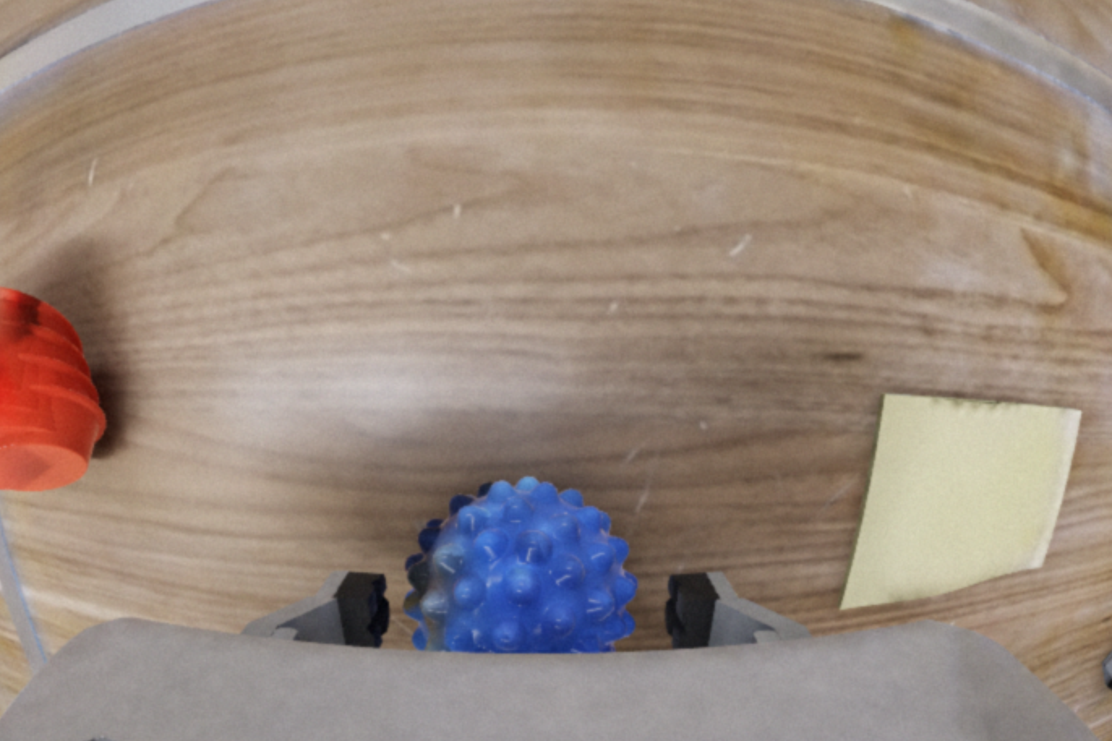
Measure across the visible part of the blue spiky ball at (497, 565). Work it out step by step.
Physical size ≈ 5.5 cm
Endpoints: (405, 565), (622, 565)
Apparent size = 622 - 405 = 217 px
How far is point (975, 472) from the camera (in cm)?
16.4
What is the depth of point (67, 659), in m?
0.081
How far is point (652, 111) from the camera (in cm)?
14.3
